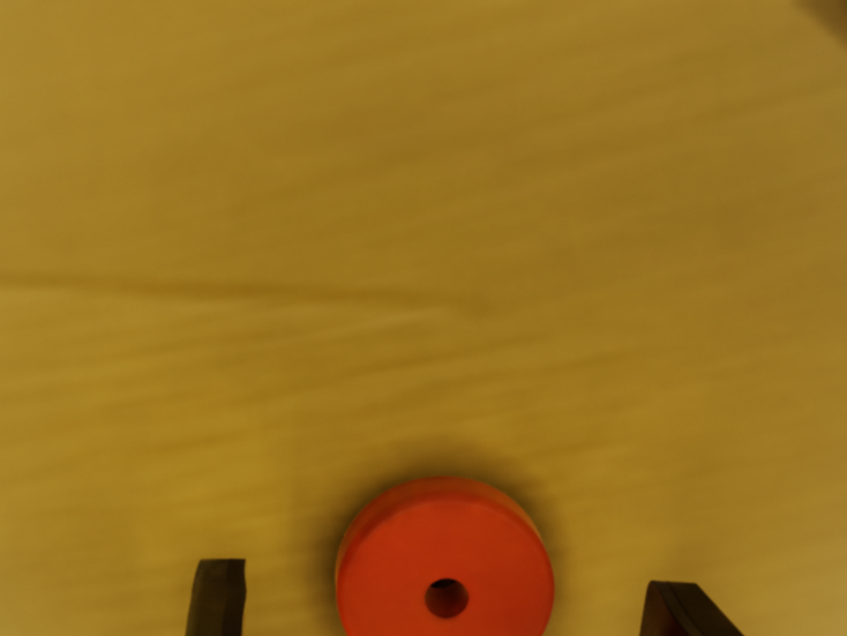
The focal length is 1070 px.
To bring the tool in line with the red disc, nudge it right.
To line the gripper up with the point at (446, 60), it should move 0.2cm right and 8.5cm up.
